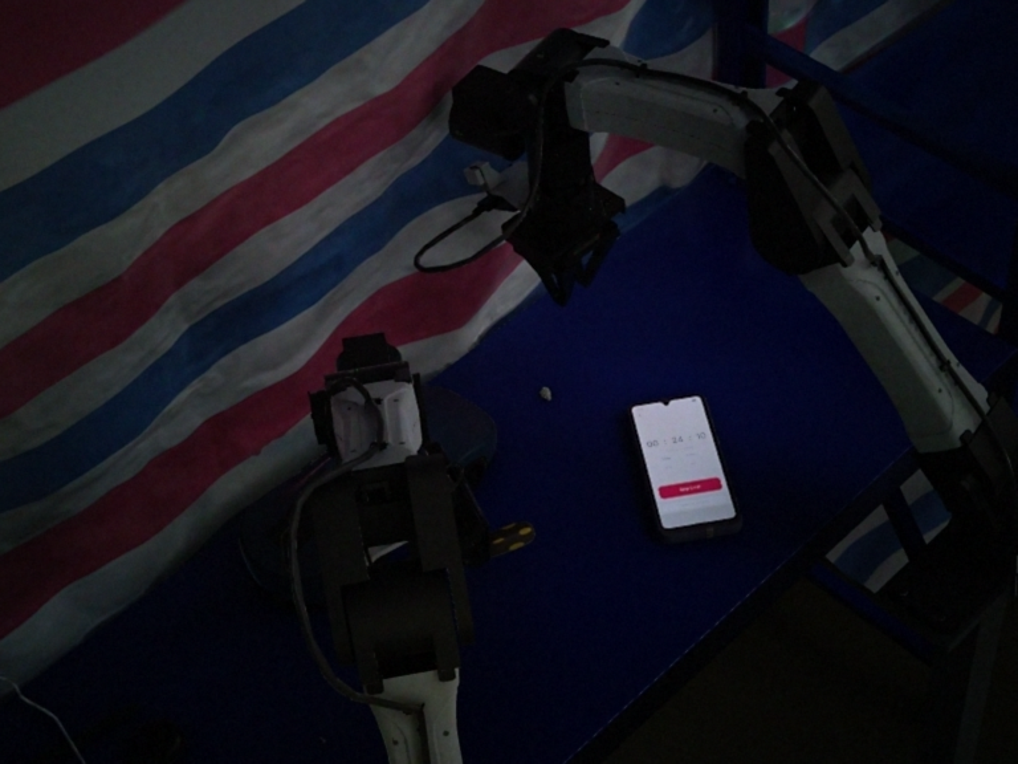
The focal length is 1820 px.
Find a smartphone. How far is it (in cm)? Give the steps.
Location: (684, 445)
Endpoints: (642, 479), (723, 458)
Apparent size = sqrt((723 - 642)**2 + (479 - 458)**2) = 84 px
Real size ~ 7.9 cm
Distance from the camera = focal length * real size / apparent size = 1820 * 7.9 / 84 = 171.2 cm
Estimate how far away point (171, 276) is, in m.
1.49
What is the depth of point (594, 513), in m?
1.69
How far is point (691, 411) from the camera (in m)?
1.75
